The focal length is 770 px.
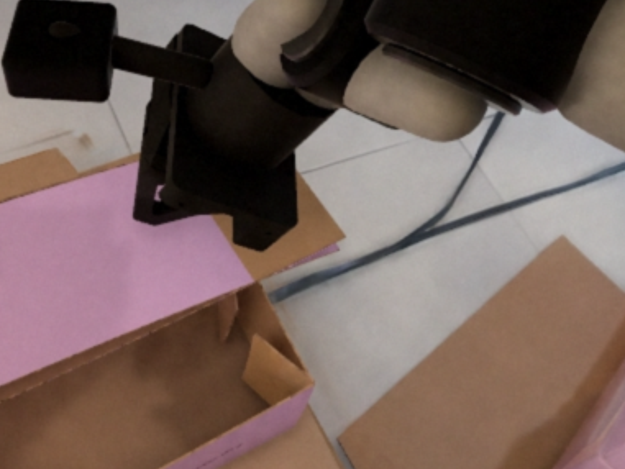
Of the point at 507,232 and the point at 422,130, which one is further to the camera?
the point at 507,232

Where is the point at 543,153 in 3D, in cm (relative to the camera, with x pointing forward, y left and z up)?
(101.5, -30.4, 10.8)

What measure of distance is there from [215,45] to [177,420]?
384mm

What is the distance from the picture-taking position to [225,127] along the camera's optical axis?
328 mm

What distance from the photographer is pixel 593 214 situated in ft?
3.205

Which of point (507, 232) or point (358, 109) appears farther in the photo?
point (507, 232)

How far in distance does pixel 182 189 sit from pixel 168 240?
141 mm

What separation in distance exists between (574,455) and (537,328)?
152 millimetres

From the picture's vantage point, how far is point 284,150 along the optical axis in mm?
340

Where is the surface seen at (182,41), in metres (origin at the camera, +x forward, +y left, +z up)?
(0.362, 0.063, 0.094)

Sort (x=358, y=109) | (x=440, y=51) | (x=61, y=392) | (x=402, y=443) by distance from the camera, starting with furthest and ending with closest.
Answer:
(x=402, y=443), (x=61, y=392), (x=358, y=109), (x=440, y=51)

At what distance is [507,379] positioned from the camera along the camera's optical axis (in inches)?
32.73

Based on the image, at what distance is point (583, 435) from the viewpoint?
0.773 meters

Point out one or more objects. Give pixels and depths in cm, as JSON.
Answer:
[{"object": "dark grey strap", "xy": [273, 295], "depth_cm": 81.5}]

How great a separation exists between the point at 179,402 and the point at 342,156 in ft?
1.304

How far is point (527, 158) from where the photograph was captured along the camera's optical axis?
3.297ft

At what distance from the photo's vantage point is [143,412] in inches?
25.88

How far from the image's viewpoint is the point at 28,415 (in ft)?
2.090
